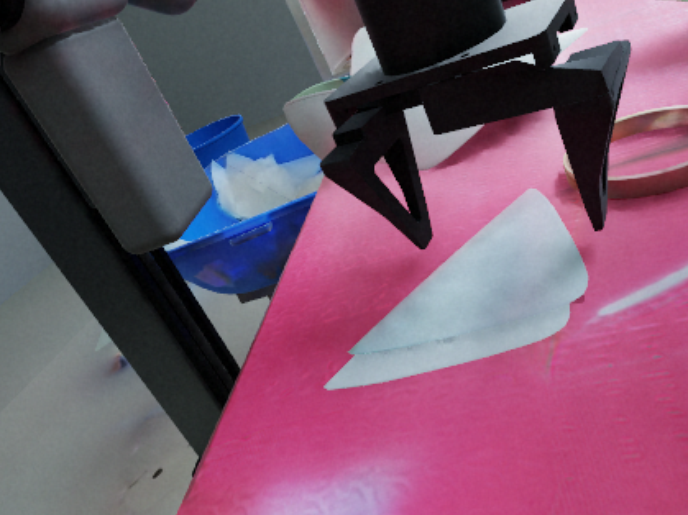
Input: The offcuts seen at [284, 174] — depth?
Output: It's 146.9 cm away.
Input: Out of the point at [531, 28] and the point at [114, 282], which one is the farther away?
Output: I think the point at [114, 282].
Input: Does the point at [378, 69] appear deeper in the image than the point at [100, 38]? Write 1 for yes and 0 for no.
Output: 0
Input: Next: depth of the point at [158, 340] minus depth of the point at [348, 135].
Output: 59.0 cm farther.
